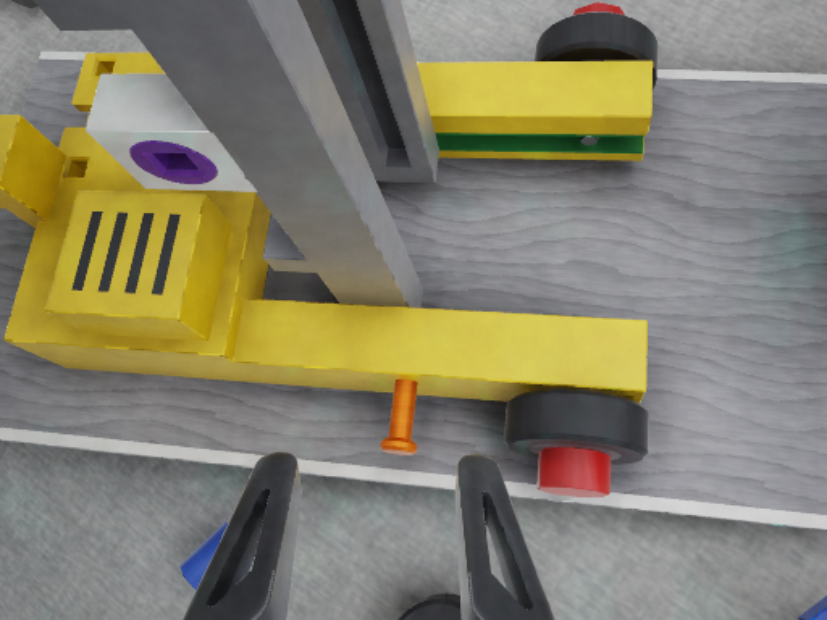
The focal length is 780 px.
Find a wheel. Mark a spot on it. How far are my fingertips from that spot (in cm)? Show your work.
Where the fingertips would meet: pixel (385, 460), depth ≈ 11.3 cm
Wheel: pixel (580, 435), depth ≈ 15.0 cm
Forward = object depth − fingertip depth = 15.0 − 11.3 = 3.7 cm
Right of the fingertips ≈ 3.6 cm
Down from the fingertips ≈ 0.2 cm
Distance = √(forward² + right² + down²) = √(3.7² + 3.6² + 0.2²) = 5.2 cm
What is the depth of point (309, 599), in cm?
19.5
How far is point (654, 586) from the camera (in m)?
0.180
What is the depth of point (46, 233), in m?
0.185
